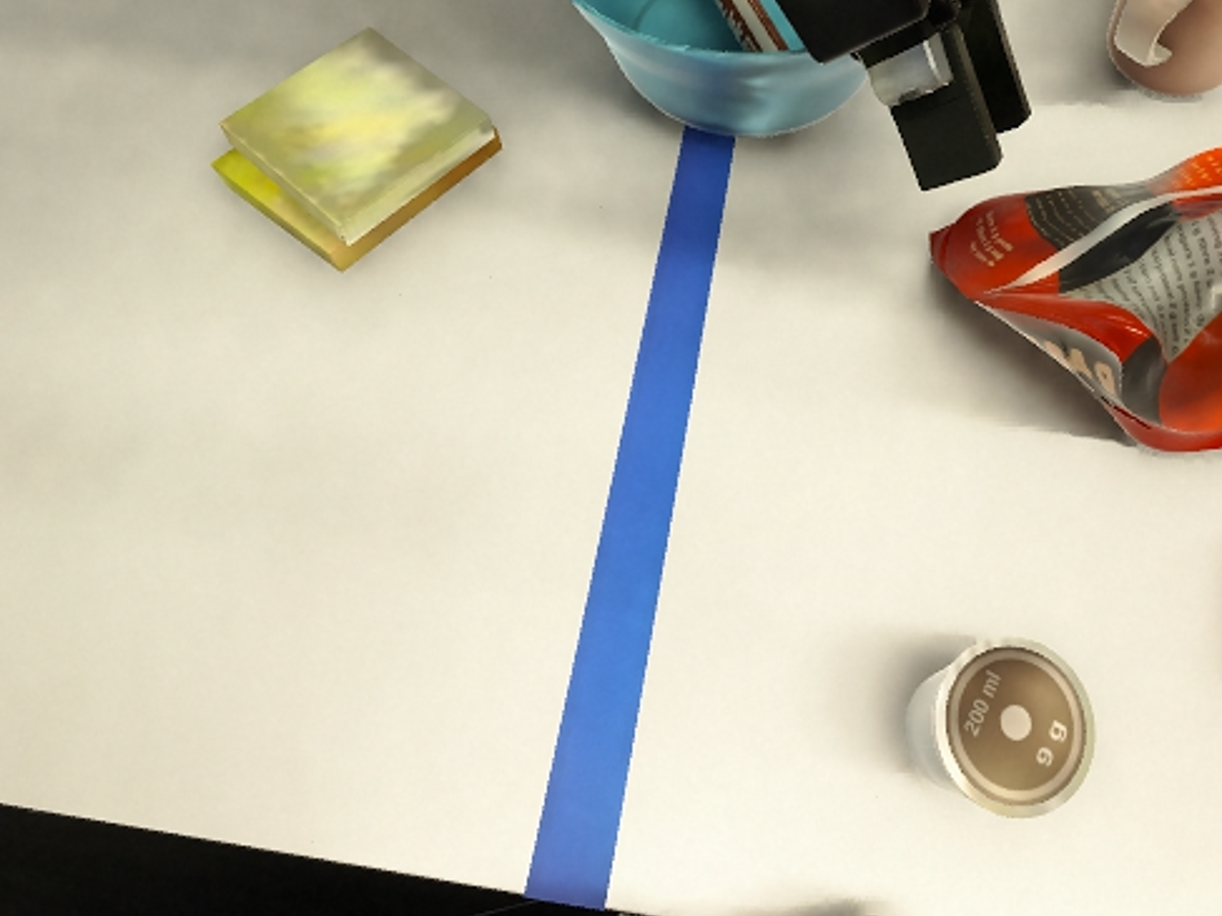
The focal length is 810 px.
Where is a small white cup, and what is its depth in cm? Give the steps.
Pixel: (989, 716)
Opposite edges: (921, 682), (1090, 763)
Span in the image = √((1090 - 921)² + (763 - 682)²) = 187 px
Actual span ≈ 5.0 cm
Depth = focal length × actual span / span in the image = 810 × 5.0 / 187 = 21.7 cm
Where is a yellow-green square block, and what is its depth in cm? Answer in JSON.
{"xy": [299, 222], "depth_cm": 33.2}
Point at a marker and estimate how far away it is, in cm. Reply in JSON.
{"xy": [754, 18], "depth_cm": 36.6}
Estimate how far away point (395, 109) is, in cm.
34.6
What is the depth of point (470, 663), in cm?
26.9
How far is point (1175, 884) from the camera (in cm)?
24.1
